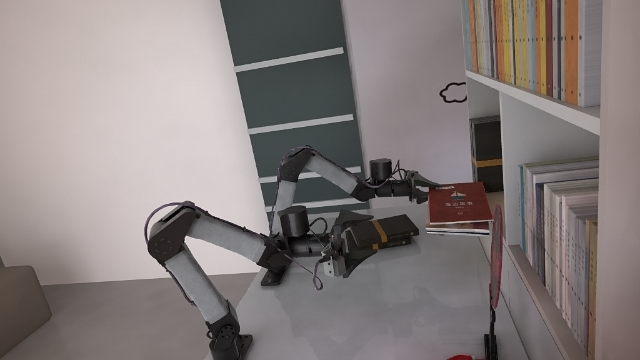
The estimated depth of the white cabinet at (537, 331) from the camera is 80 cm.
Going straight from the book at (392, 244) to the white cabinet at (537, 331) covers 70 cm.
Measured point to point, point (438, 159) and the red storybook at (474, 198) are 141 cm apart.
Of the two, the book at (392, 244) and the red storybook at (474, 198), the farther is the book.
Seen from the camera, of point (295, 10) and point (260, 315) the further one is point (295, 10).
